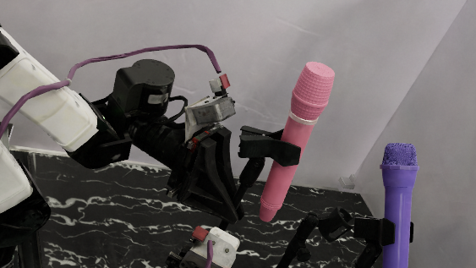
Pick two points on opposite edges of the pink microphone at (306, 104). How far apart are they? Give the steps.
Physical size ≈ 10.6 cm
Opposite edges: (289, 141), (325, 65)
Size in the image = √((325 - 289)² + (141 - 65)²) = 84 px
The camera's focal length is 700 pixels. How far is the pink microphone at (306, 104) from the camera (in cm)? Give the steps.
Depth = focal length · physical size / size in the image = 700 · 10.6 / 84 = 88.3 cm
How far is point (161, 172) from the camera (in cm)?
129.8
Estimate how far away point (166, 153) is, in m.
0.93
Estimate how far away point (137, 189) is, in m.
1.23
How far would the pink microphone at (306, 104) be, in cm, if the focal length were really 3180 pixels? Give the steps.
Depth = focal length · physical size / size in the image = 3180 · 10.6 / 84 = 401.3 cm
